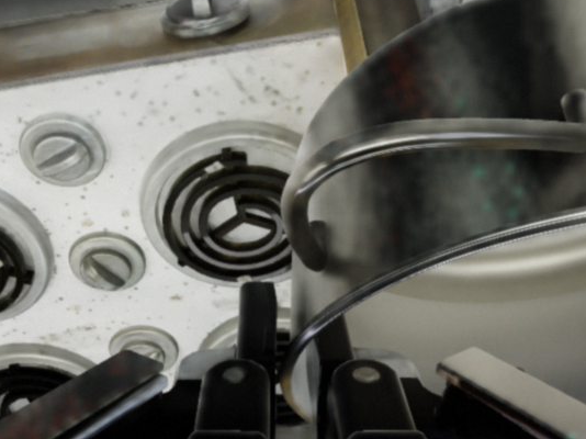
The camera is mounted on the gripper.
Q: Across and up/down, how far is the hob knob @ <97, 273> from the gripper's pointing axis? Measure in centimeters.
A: left: 11.7 and down: 14.5
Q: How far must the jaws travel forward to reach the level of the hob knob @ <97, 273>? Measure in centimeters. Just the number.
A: 32.5
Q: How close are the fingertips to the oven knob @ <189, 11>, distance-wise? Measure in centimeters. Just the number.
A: 34.1
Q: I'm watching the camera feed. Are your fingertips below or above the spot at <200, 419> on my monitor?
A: above
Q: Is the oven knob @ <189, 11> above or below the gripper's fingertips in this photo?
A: above
